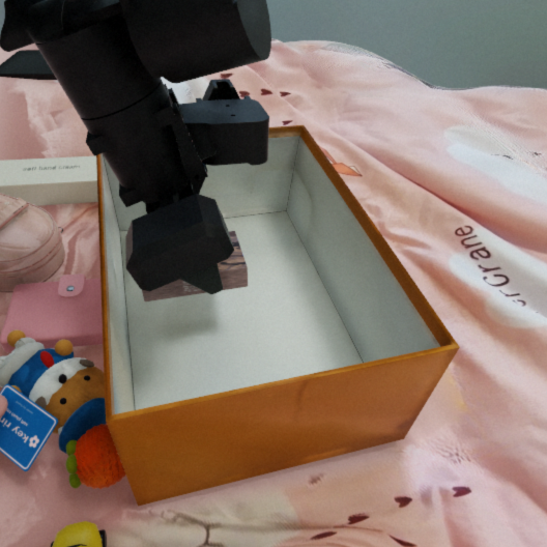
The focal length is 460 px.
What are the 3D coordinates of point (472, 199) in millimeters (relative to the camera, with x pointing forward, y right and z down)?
(553, 240, -90)

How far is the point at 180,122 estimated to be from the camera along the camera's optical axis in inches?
11.07

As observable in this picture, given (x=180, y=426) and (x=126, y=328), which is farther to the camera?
(x=126, y=328)

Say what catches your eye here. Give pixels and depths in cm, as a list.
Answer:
- plush keychain (58, 383): 32.1 cm
- pink duvet (350, 95): 68.5 cm

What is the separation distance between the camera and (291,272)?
1.560 feet

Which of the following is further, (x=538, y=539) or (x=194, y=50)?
(x=538, y=539)

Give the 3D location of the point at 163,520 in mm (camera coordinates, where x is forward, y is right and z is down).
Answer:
(306, -74, 164)

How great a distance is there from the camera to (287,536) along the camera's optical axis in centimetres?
30.3

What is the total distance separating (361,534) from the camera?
0.296m

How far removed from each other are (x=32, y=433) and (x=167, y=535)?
11.2cm

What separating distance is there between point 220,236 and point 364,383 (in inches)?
4.89

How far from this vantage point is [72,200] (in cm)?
52.2

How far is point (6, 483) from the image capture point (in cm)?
31.2

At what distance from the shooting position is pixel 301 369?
394 mm

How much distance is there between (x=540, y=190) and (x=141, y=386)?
51.6cm

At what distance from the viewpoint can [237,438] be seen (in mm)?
283

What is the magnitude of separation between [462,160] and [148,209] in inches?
17.56

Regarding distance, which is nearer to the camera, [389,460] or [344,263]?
[389,460]
